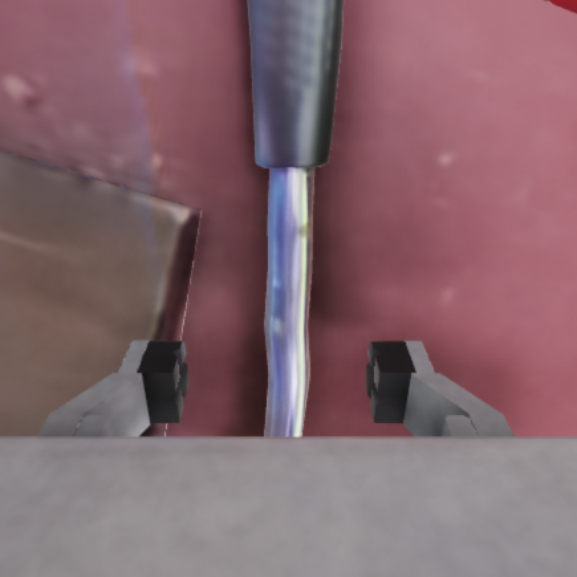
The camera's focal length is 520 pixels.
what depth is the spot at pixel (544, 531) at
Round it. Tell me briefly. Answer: The spot at pixel (544, 531) sits 8 centimetres from the camera.
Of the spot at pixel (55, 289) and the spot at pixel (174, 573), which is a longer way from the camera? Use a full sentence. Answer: Between the spot at pixel (174, 573) and the spot at pixel (55, 289), the one that lies farther from the camera is the spot at pixel (55, 289).
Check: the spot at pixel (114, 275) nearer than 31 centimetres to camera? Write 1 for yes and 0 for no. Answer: 1
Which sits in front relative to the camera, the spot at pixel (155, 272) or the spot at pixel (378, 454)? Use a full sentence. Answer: The spot at pixel (155, 272) and the spot at pixel (378, 454) differ in depth, and the closer of them is the spot at pixel (378, 454).
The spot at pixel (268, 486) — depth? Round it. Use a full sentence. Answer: In camera coordinates, the spot at pixel (268, 486) has a depth of 9 centimetres.
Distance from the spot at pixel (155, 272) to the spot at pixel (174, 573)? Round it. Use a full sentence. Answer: As the crow flies, the spot at pixel (174, 573) to the spot at pixel (155, 272) is 10 centimetres.
